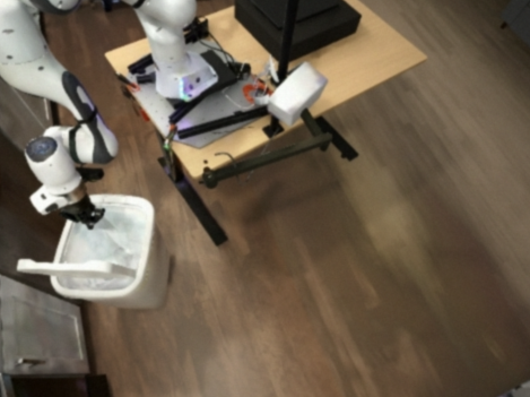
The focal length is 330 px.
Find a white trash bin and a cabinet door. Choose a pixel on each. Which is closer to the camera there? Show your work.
White trash bin: pixel (124, 264), depth ≈ 139.3 cm
Cabinet door: pixel (55, 329), depth ≈ 125.1 cm
Compare the depths: 125.1 < 139.3
Closer: cabinet door
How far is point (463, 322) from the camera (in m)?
1.80
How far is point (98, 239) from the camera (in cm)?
136.6
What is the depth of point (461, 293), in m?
1.87
